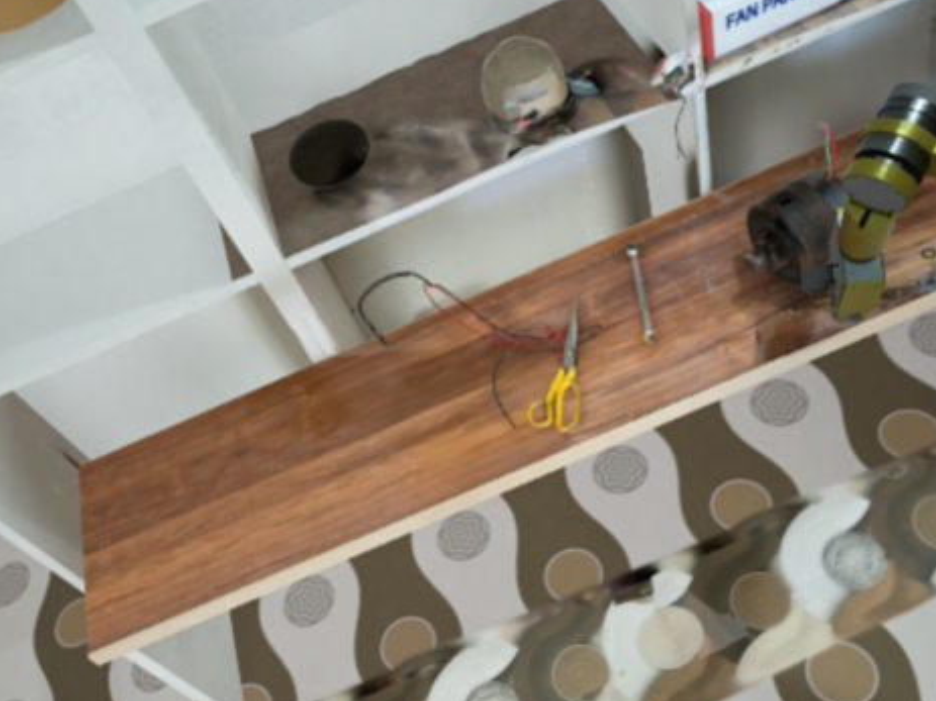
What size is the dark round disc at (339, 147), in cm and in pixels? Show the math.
Real span ≈ 12.1 cm
Edges: (291, 172), (367, 133)
Span in pixels = √((367 − 291)² + (172 − 133)²) = 85 px
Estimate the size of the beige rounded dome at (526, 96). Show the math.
Real span ≈ 12.5 cm
Edges: (526, 36), (526, 133)
Span in pixels = 133 − 36 = 97 px
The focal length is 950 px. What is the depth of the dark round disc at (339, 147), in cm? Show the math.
Distance from the camera = focal length × real span / span in pixels = 950 × 12.1 / 85 = 135.2 cm
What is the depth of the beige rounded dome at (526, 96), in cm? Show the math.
Distance from the camera = focal length × real span / span in pixels = 950 × 12.5 / 97 = 122.4 cm
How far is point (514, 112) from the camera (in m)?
1.28
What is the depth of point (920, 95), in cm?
85.4
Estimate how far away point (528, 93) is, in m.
1.26
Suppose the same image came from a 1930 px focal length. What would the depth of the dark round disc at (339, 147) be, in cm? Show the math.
Distance from the camera = focal length × real span / span in pixels = 1930 × 12.1 / 85 = 274.7 cm
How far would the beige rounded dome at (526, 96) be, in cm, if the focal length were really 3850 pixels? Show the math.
Distance from the camera = focal length × real span / span in pixels = 3850 × 12.5 / 97 = 496.1 cm
